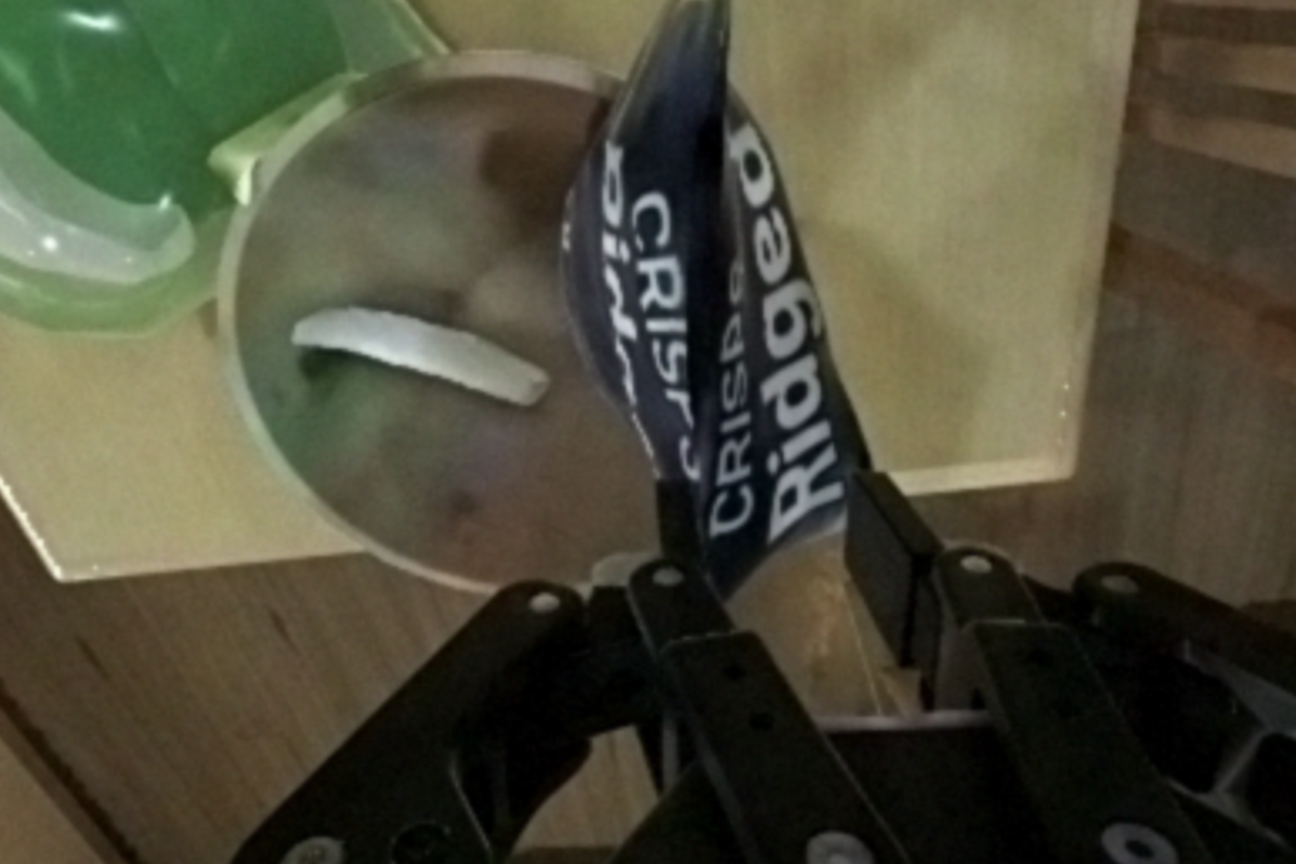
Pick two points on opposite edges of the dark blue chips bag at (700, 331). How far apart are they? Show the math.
True size ≈ 15.7 cm
Endpoints: (626, 82), (769, 558)
Size in pixels = √((769 - 626)² + (558 - 82)²) = 497 px
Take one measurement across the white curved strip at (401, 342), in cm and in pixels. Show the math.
True size ≈ 14.6 cm
Endpoints: (308, 318), (548, 382)
Size in pixels = √((548 - 308)² + (382 - 318)²) = 248 px
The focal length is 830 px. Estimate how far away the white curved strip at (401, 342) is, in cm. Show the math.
Distance = focal length · true size / size in pixels = 830 · 14.6 / 248 = 48.9 cm
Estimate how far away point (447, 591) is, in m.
1.617
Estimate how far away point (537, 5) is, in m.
0.428
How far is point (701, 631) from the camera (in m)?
0.110
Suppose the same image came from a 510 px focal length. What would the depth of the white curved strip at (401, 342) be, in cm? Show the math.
Distance = focal length · true size / size in pixels = 510 · 14.6 / 248 = 30.0 cm
